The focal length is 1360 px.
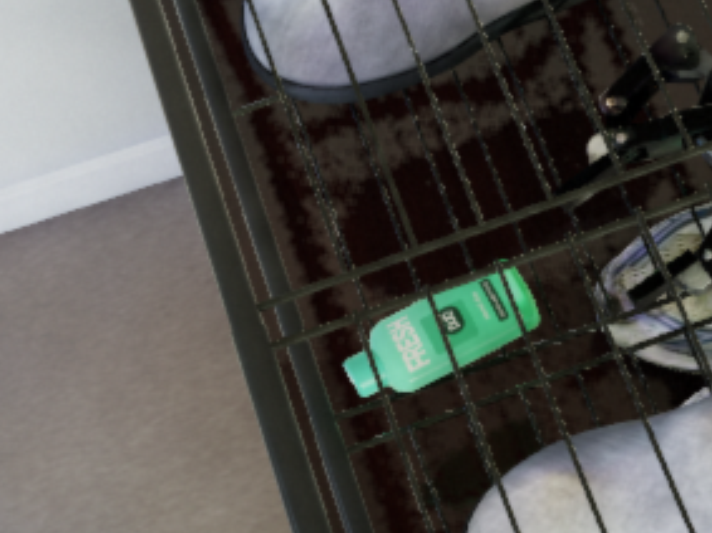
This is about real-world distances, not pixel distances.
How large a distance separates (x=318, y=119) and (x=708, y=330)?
0.992 feet

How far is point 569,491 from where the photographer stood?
23.39 inches

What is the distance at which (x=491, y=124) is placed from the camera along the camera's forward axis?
895 millimetres

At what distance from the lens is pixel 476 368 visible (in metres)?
0.688

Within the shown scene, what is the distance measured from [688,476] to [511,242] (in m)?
0.319

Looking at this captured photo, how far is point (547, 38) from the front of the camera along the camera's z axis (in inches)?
35.89

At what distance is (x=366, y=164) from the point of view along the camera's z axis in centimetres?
89.9

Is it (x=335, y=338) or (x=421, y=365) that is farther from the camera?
(x=335, y=338)

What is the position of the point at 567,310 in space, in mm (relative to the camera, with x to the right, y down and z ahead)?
(132, 27, 842)

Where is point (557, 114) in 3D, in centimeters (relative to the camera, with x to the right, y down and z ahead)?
(13.3, -10.1, 89.1)

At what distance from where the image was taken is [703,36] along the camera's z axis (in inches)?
35.21

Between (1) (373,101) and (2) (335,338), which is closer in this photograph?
(2) (335,338)

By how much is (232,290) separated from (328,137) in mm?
393

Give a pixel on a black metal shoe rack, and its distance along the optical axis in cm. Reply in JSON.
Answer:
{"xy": [215, 225], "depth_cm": 54.2}

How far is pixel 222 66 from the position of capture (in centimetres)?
94.3

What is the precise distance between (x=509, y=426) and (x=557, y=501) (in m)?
0.228

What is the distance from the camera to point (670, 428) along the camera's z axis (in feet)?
1.909
